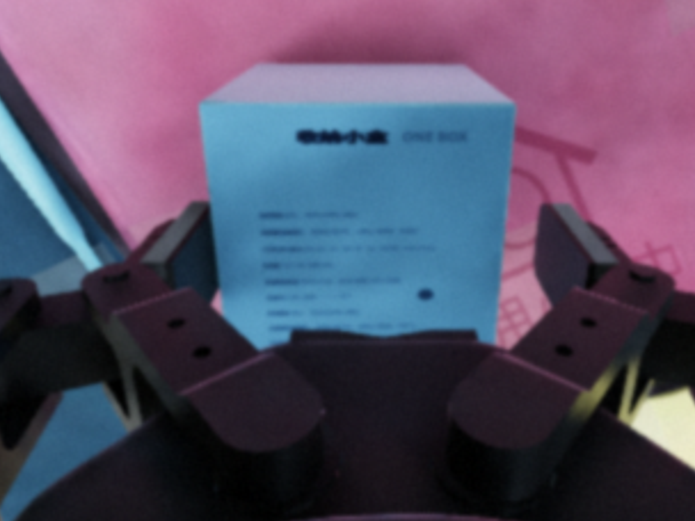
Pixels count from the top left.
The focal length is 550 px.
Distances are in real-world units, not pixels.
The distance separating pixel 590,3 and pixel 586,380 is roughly 6.0 inches.
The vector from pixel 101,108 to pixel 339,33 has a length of 3.4 inches.
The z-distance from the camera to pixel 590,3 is 6.7 inches.
